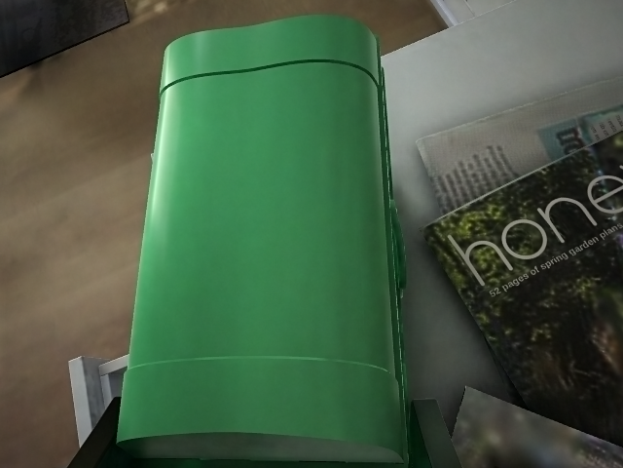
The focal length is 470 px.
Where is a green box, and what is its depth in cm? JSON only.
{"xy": [278, 139], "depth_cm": 12.8}
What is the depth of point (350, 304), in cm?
11.4
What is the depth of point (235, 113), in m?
0.134
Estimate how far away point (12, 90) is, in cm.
115.4
